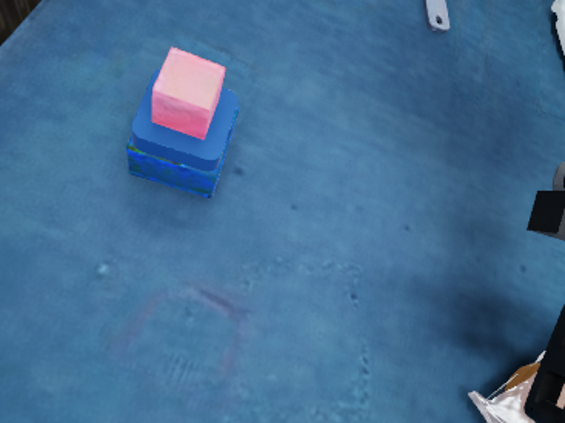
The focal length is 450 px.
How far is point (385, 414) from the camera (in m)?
0.33
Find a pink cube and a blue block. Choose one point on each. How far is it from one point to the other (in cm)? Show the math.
Pink cube: at (190, 94), depth ≈ 27.3 cm
Blue block: at (190, 166), depth ≈ 31.3 cm
Difference across the image ≈ 4.0 cm
Depth difference = 31.3 - 27.3 = 4.0 cm
Distance = √(difference across the image² + depth difference²) = √(4.0² + 4.0²) = 5.7 cm
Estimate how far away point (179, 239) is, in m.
0.33
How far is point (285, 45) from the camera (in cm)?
42.6
